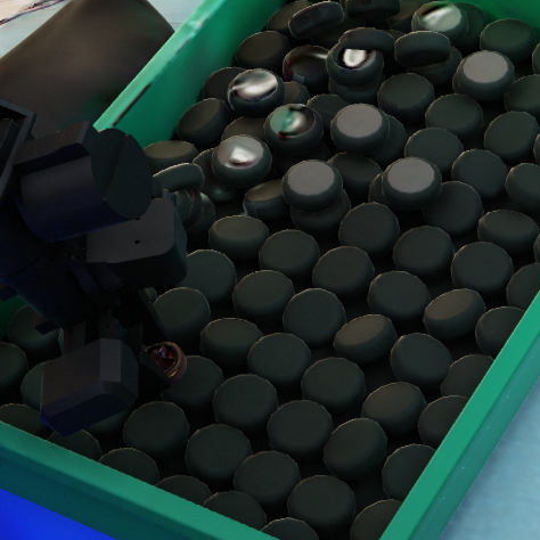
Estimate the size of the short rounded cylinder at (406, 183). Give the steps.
Actual size ≈ 4.3 cm
Opposite edges: (381, 183), (441, 183)
Apparent size = 441 - 381 = 60 px
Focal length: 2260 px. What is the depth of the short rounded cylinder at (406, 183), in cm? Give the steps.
Distance from the camera = focal length · actual size / apparent size = 2260 · 4.3 / 60 = 162.0 cm
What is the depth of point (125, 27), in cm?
173.9
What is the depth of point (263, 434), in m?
1.517
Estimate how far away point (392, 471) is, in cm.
146.5
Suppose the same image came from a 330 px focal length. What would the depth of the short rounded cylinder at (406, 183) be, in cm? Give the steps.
Distance from the camera = focal length · actual size / apparent size = 330 · 4.3 / 60 = 23.6 cm
